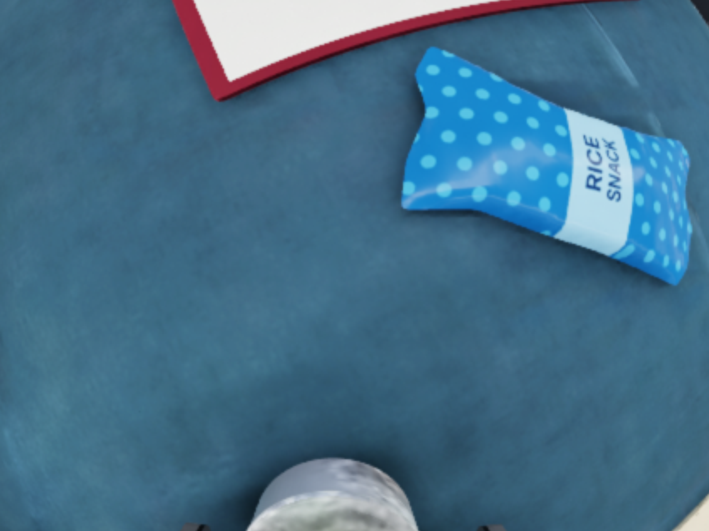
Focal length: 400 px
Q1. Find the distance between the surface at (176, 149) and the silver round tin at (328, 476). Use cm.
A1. Approx. 12.2 centimeters

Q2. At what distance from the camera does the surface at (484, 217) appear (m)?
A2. Approx. 0.132 meters

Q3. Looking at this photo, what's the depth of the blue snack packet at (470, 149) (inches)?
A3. Approx. 4.7 inches

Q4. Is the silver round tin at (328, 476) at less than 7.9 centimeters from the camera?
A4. No

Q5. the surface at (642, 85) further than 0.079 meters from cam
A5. Yes

